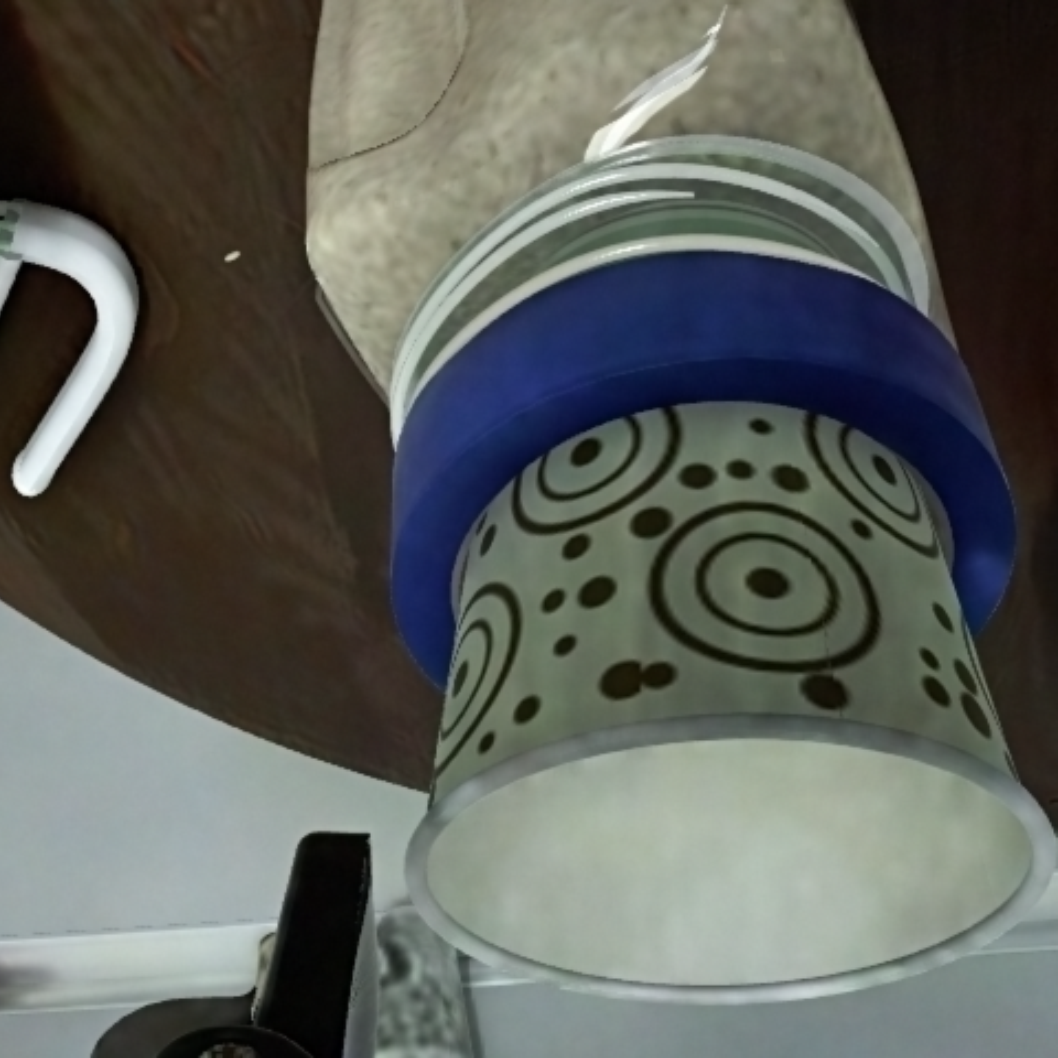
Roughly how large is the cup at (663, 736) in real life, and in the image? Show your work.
True size ≈ 7.8 cm
Edges: (412, 834), (965, 620)
Apparent size = √((965 − 412)² + (834 − 620)²) = 593 px
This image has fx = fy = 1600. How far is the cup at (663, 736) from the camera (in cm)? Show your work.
Distance from the camera = focal length × true size / apparent size = 1600 × 7.8 / 593 = 21.0 cm
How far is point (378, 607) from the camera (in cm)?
52.8
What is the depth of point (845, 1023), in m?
1.046
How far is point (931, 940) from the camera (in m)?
0.236
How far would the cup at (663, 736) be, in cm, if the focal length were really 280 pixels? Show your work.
Distance from the camera = focal length × true size / apparent size = 280 × 7.8 / 593 = 3.7 cm
